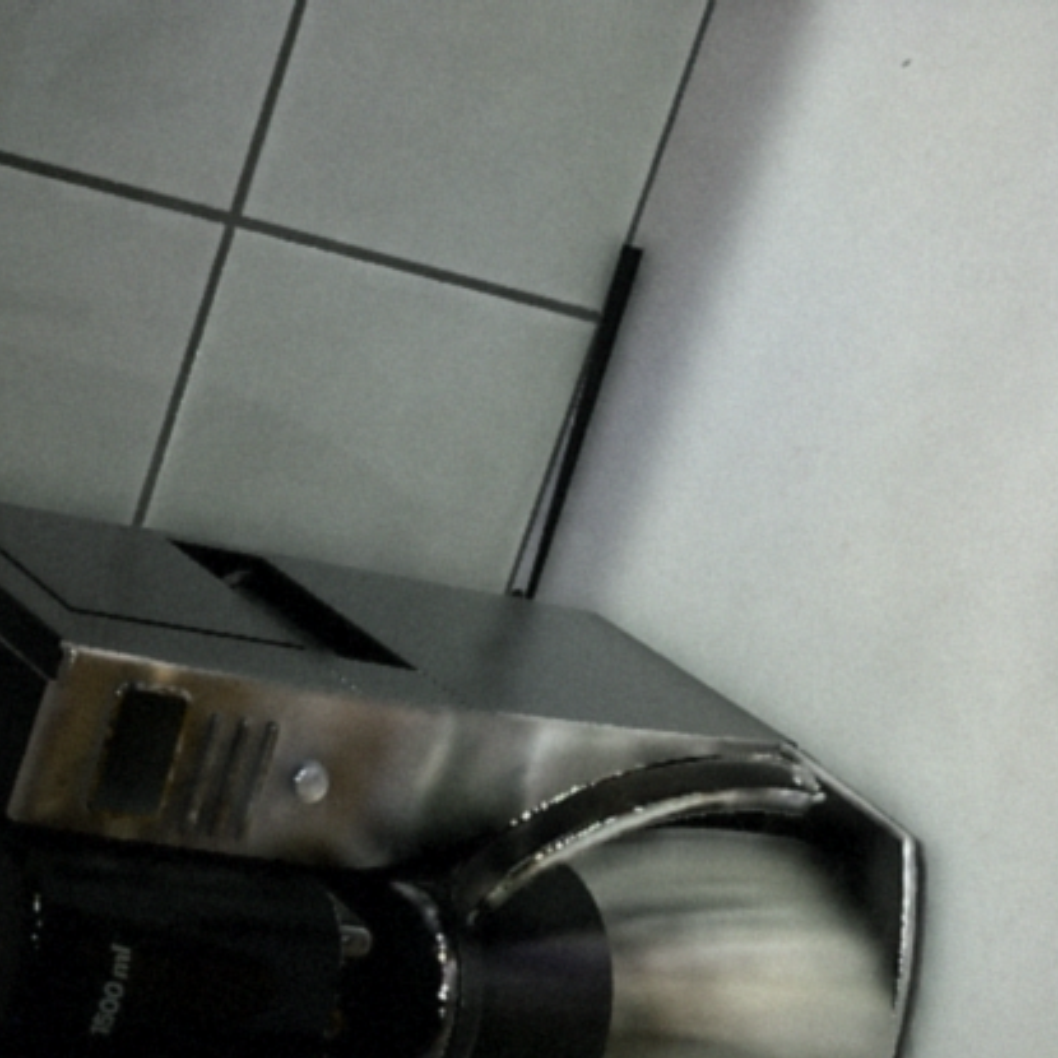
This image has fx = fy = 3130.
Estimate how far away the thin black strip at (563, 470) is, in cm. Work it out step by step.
Physical size: about 16.9 cm
Opposite edges: (525, 593), (634, 244)
Size in pixels = sqrt((634 - 525)^2 + (593 - 244)^2) = 366 px
Depth = focal length * physical size / size in pixels = 3130 * 16.9 / 366 = 144.5 cm
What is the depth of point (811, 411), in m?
1.330
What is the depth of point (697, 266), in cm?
139.8
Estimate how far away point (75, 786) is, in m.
1.070
